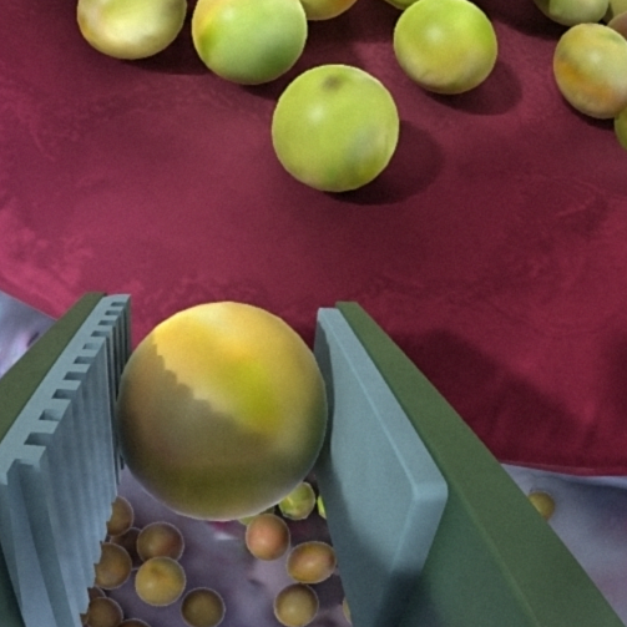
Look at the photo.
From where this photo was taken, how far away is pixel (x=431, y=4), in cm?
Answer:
It's 13.2 centimetres away.
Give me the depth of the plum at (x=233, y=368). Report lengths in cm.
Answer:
The plum at (x=233, y=368) sits about 5.9 centimetres away.
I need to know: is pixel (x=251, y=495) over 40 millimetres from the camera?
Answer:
Yes.
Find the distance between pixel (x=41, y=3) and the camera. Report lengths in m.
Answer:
Looks like 0.126 metres.
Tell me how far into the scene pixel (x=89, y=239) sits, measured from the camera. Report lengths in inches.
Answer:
That's 4.4 inches.
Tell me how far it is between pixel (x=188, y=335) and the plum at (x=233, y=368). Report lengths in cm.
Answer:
About 0.8 centimetres, straight-line.
